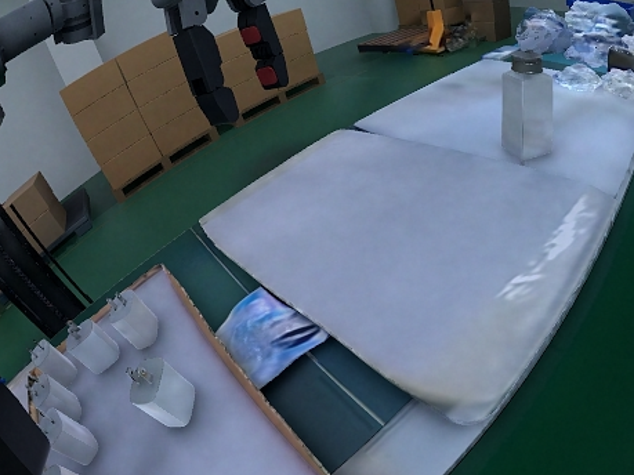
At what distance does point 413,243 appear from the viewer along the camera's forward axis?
32.7cm

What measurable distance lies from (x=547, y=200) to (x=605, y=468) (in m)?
0.27

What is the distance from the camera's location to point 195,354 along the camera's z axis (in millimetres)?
300

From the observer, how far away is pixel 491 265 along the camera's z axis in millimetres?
278

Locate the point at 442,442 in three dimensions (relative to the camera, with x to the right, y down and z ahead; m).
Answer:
(0.081, 0.136, 0.196)

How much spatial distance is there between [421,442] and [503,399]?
6.4 cm

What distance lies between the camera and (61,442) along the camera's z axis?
21.0 centimetres

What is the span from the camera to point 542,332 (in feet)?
0.73

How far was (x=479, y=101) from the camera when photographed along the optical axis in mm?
550

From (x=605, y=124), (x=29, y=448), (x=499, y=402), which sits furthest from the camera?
(x=605, y=124)

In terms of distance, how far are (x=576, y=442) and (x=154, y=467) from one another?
1.045 ft

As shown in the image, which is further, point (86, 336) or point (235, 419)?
point (86, 336)

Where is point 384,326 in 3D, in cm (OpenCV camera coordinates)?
(5.2, 7.0, 26.6)

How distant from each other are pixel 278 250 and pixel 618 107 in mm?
623

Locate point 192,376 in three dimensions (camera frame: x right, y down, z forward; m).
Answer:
(-0.111, 0.120, 0.282)

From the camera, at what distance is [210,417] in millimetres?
246

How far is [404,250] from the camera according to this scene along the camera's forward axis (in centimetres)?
32.4

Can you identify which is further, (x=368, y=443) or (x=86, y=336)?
(x=86, y=336)

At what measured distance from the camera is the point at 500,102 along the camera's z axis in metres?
0.53

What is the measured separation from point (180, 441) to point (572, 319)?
0.34m

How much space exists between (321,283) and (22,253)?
83.0 cm

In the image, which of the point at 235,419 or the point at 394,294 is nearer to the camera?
the point at 235,419

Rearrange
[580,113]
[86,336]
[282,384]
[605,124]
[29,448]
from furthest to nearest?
[580,113] > [605,124] > [86,336] > [282,384] > [29,448]
